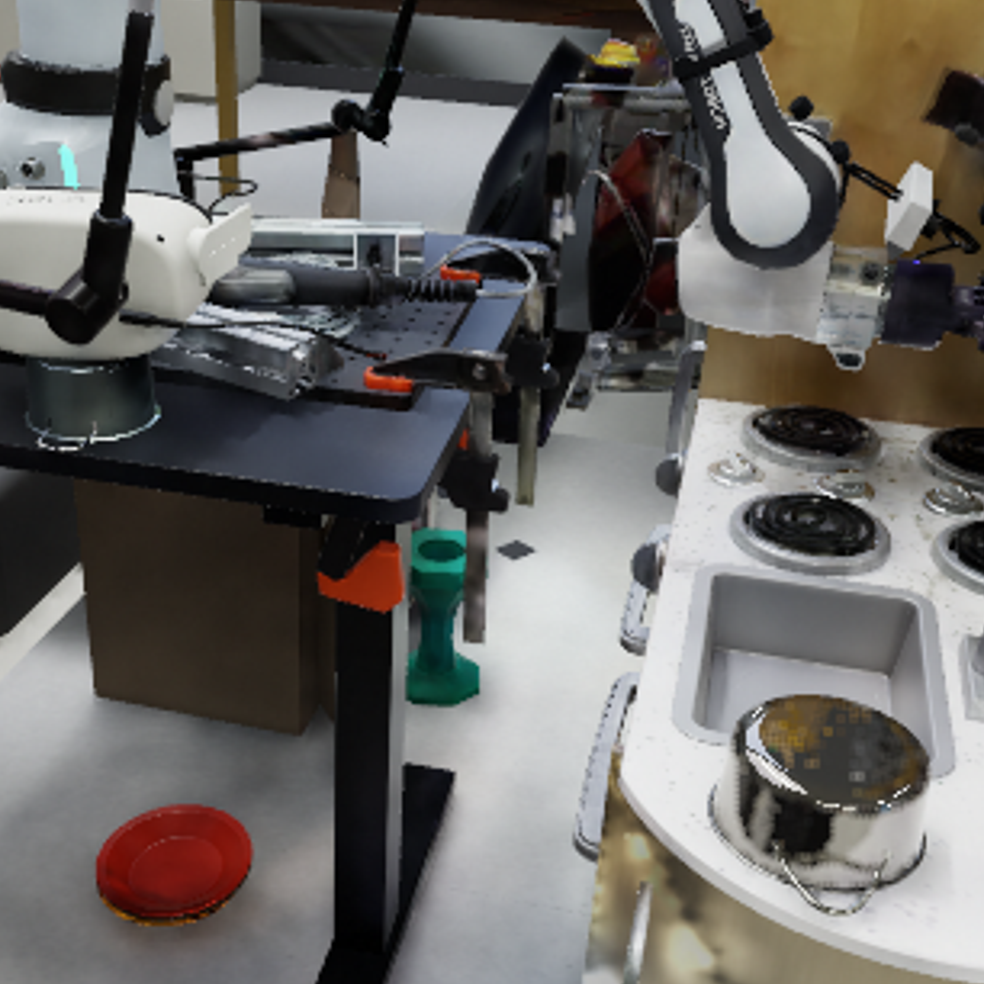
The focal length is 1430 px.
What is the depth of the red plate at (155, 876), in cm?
162.5
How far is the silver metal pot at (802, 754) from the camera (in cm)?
88.6
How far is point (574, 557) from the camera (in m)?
2.35
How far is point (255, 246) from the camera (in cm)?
127.7
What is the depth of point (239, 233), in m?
1.01
